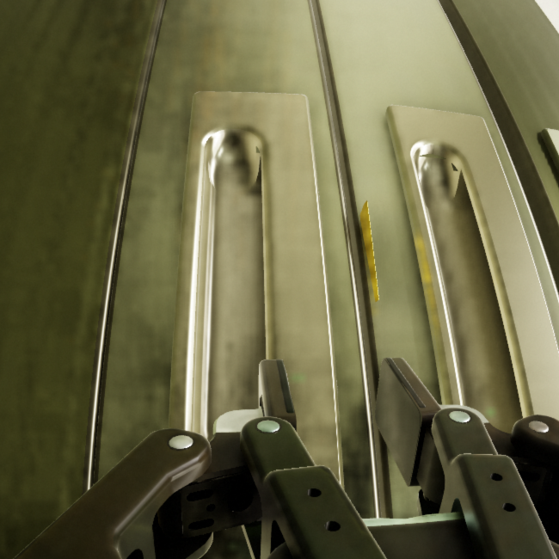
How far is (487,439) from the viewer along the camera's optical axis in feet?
0.363

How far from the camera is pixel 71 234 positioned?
0.201 m

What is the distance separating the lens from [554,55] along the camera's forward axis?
318mm

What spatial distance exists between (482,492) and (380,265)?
0.129 m

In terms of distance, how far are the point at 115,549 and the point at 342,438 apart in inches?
3.97

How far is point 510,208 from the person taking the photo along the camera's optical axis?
0.226m

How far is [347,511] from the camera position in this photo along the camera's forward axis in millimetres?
82

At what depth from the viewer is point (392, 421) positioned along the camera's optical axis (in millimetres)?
150

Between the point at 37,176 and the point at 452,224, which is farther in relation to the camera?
the point at 452,224

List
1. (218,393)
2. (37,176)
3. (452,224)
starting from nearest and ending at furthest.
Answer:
(218,393) → (37,176) → (452,224)

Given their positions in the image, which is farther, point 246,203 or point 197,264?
point 246,203

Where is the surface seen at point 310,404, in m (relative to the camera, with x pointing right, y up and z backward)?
(0.009, -0.038, -0.168)

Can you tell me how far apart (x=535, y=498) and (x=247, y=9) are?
286 millimetres

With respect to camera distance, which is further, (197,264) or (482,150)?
(482,150)

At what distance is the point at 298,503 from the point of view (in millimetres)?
84

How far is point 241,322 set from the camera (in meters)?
0.199

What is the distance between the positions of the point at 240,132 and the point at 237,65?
5.3 centimetres

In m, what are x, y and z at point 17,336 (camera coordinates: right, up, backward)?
(-0.089, -0.018, -0.176)

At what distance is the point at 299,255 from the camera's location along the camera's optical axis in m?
0.198

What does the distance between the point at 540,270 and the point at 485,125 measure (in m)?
0.081

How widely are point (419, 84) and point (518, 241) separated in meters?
0.107

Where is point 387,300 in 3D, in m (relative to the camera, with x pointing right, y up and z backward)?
(0.039, -0.007, -0.200)

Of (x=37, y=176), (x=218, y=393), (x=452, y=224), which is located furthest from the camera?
(x=452, y=224)
